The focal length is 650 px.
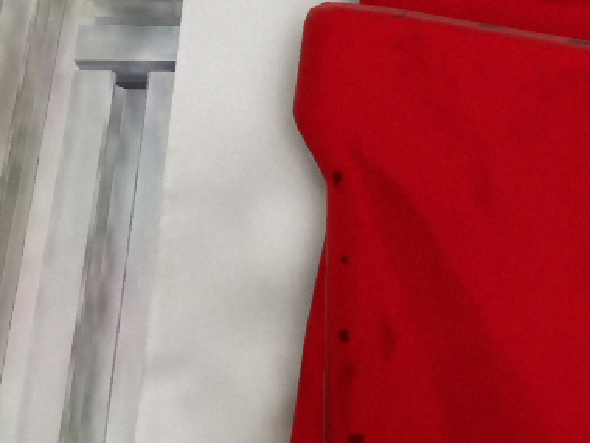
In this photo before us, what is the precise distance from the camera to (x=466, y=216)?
119 millimetres

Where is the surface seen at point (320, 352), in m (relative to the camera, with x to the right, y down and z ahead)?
(0.005, 0.023, 0.115)

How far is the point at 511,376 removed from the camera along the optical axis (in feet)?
0.360

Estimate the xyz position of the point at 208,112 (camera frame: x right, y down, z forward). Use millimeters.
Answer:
(-18, -23, 137)

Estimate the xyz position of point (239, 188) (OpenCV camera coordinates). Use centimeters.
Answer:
(-1.1, -0.7, 13.1)

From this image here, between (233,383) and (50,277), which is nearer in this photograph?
(233,383)

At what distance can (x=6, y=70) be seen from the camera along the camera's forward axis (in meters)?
0.193

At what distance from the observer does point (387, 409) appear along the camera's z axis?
109 millimetres

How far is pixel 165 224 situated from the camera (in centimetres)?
13.0

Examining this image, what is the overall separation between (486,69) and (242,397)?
3.14 inches

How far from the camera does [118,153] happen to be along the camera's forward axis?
16.6 cm

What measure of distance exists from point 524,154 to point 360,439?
0.201 ft

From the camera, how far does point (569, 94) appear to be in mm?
126

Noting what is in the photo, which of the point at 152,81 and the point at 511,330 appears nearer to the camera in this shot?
the point at 511,330

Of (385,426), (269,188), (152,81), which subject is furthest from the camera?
(152,81)

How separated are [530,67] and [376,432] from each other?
77 millimetres

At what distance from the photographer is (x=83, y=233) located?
15.0 centimetres

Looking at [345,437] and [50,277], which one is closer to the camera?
[345,437]

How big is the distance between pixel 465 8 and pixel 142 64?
0.258 feet

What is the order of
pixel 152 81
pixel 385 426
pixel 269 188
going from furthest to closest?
pixel 152 81
pixel 269 188
pixel 385 426

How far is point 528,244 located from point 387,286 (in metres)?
0.027

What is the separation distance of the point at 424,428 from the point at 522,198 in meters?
0.046

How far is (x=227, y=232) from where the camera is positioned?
0.421 feet
